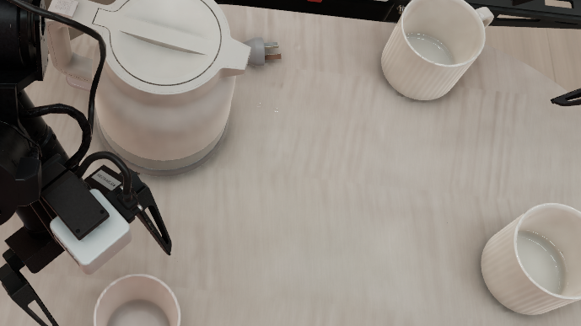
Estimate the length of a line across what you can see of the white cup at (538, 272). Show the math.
Real size ≈ 12.1 cm
Opposite edges: (513, 310), (580, 211)
Size in pixels = sqrt((580 - 513)^2 + (310 - 211)^2) = 120 px
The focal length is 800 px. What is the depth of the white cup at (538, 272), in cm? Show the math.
Distance from the camera = focal length * real size / size in pixels = 800 * 12.1 / 120 = 80.7 cm
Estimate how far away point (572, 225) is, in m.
0.790
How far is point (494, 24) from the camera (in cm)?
107.5
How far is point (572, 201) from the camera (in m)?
0.876
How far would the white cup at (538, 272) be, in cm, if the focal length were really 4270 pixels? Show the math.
Distance from the camera = focal length * real size / size in pixels = 4270 * 12.1 / 120 = 430.6 cm
